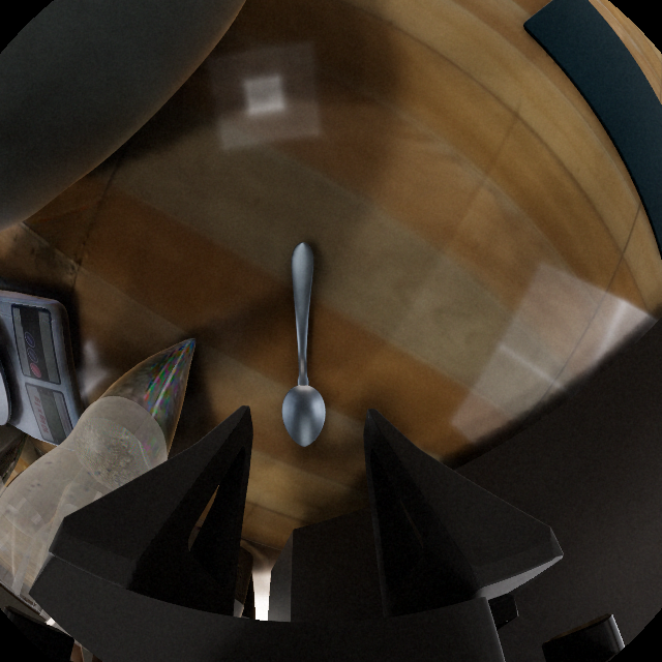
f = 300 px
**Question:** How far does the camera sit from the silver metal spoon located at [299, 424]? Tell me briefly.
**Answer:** About 8.0 inches.

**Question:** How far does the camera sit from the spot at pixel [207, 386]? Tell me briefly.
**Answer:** About 7.8 inches.

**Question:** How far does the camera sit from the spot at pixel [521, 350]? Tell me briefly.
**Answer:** About 8.0 inches.

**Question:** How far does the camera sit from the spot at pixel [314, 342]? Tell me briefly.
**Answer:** About 7.5 inches.

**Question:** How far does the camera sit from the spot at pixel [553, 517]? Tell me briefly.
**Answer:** About 4.3 inches.

